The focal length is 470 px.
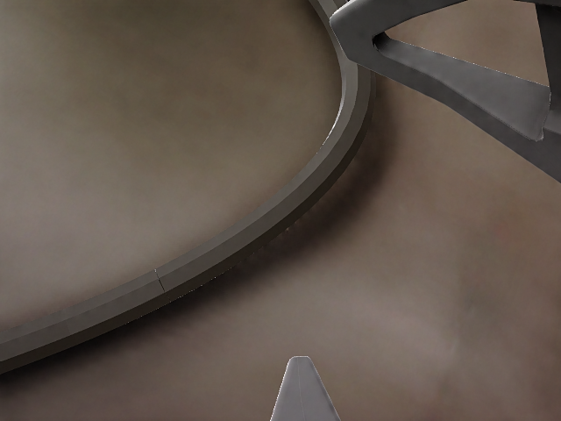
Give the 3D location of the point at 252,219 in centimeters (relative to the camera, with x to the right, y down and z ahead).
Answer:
(-1.1, 0.4, 18.4)

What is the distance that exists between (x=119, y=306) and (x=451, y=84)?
5.21 inches

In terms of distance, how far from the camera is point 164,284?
0.570 ft

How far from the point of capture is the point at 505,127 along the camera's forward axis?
0.352 ft

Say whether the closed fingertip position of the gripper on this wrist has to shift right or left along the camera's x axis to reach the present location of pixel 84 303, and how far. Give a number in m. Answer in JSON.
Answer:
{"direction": "left", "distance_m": 0.076}

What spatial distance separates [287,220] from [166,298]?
0.055 m

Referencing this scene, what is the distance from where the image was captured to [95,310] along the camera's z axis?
0.554 feet

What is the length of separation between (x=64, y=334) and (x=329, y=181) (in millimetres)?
115

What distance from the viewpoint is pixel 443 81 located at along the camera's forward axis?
4.57 inches

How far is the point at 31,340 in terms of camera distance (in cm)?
16.3

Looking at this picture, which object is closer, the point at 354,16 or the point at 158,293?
the point at 354,16

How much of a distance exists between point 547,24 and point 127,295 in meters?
0.150

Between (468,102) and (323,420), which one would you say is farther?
(468,102)

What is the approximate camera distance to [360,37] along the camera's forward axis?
0.413 ft

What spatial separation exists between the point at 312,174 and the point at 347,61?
5.7 cm

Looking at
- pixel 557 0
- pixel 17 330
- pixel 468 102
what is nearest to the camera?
pixel 557 0

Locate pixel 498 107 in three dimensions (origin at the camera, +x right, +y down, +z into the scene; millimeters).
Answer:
(50, -24, 109)

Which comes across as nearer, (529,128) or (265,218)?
(529,128)

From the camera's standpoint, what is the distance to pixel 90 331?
169 millimetres

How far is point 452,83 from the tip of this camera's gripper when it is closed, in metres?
0.079

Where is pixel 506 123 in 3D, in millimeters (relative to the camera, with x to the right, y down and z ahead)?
(51, -20, 106)

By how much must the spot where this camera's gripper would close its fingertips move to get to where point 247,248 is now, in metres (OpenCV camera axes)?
(-0.017, -0.024, 0.071)

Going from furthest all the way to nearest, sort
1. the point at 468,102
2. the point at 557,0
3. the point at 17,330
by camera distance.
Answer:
the point at 17,330
the point at 468,102
the point at 557,0

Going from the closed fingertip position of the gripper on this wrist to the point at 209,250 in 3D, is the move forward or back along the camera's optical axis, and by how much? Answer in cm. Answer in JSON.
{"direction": "forward", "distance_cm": 6.8}

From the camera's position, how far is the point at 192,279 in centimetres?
17.6

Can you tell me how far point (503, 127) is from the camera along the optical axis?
0.108m
